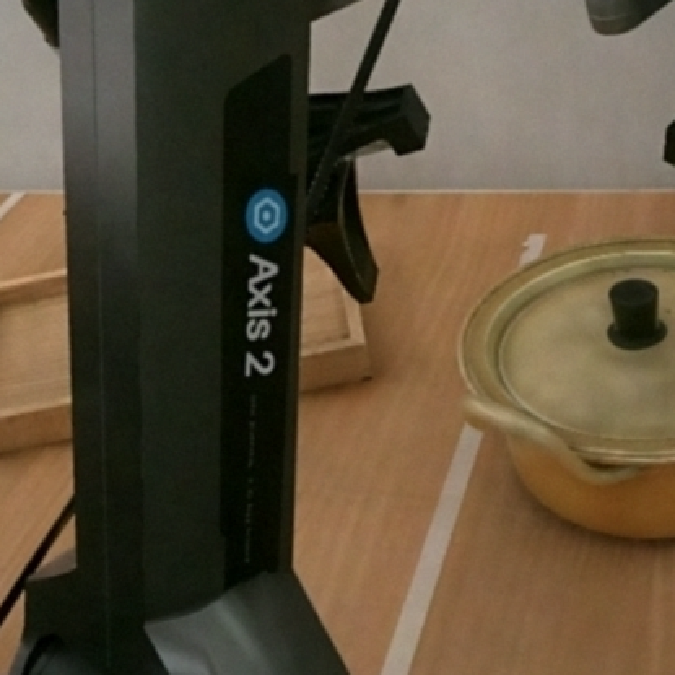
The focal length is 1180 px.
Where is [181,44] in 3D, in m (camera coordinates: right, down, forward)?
(-0.032, -0.060, 0.239)

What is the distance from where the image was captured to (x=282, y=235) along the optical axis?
0.271 meters

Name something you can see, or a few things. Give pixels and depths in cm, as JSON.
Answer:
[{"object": "gold pot lid", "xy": [587, 350], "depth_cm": 55.5}]

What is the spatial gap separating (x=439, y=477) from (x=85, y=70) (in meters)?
0.397

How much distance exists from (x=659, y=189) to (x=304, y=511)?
1.174 feet

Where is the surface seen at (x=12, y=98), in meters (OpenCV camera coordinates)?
(-0.257, -0.189, 0.926)

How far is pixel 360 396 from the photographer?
26.70 inches

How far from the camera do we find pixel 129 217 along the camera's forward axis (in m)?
0.252

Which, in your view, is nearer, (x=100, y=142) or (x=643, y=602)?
(x=100, y=142)

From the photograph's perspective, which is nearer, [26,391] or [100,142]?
[100,142]

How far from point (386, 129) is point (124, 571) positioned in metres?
0.213

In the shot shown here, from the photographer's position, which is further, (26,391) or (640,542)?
(26,391)

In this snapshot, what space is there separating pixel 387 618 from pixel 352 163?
0.206 m

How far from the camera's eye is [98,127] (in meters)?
0.252

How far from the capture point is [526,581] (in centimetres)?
54.5

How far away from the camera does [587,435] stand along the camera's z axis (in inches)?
20.17

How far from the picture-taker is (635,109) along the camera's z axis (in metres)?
0.767

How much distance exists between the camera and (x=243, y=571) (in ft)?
0.981
